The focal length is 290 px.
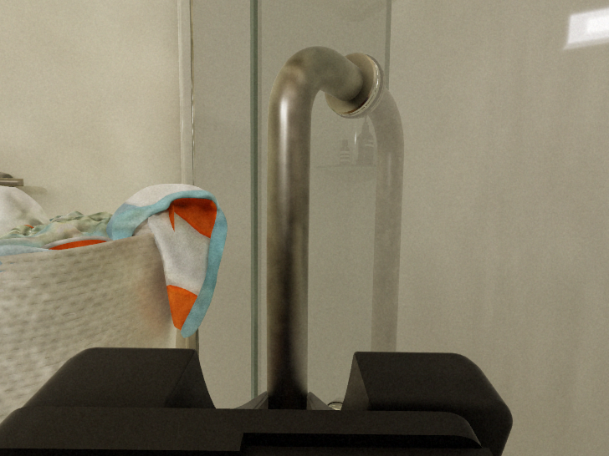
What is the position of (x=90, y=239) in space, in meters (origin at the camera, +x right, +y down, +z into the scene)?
(-0.259, 0.013, 0.354)

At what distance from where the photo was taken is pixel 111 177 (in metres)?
0.81

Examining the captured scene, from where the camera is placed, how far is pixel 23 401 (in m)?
0.30

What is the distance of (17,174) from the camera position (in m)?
0.70

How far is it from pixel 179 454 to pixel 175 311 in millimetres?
444

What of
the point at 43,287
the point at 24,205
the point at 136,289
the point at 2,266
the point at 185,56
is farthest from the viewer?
the point at 185,56

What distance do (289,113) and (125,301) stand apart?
14.51 inches

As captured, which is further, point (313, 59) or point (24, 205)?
point (24, 205)

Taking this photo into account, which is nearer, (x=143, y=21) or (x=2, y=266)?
(x=2, y=266)

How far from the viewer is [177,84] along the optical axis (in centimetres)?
89.5

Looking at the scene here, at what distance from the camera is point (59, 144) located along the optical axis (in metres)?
0.74

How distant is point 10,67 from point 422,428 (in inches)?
40.54

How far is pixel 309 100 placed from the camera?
12.0 cm

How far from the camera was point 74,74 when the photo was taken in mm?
747

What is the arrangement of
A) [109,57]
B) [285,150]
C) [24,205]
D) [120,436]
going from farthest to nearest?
[109,57], [24,205], [285,150], [120,436]

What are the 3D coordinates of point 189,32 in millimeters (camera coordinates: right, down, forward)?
(-349, -595, 883)

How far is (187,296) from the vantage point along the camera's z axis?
42.0cm

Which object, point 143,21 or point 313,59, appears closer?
point 313,59

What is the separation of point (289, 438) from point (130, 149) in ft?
3.20

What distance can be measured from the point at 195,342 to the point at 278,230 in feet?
3.26

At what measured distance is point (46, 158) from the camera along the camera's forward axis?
0.73m

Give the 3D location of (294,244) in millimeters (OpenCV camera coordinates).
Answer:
(-4, 6, 120)
